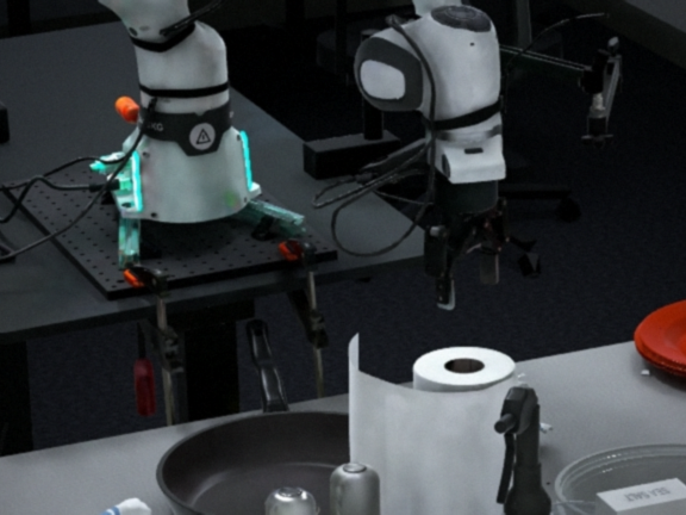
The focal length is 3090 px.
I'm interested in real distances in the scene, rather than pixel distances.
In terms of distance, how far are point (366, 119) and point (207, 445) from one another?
735 millimetres

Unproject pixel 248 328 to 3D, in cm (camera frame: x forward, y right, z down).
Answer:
(379.7, -11.6, 8.7)

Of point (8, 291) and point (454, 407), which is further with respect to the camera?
point (8, 291)

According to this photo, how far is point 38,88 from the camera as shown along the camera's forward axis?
181.09 inches

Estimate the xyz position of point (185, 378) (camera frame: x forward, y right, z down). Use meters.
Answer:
(3.899, -0.199, 0.153)

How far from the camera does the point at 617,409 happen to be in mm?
3767

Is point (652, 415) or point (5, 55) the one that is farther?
point (5, 55)

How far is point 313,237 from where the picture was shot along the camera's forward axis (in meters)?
3.915

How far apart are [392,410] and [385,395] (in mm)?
17

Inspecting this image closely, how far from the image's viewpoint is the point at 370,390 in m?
3.159

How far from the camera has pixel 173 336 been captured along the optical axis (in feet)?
12.281

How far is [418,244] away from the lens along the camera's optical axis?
3912 millimetres

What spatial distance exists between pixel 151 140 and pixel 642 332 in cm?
66.5

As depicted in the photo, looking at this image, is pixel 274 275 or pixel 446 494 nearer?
pixel 446 494

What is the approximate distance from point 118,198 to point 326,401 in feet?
1.281

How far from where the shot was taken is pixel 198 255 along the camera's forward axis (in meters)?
3.871

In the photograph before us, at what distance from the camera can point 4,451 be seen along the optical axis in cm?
493.4
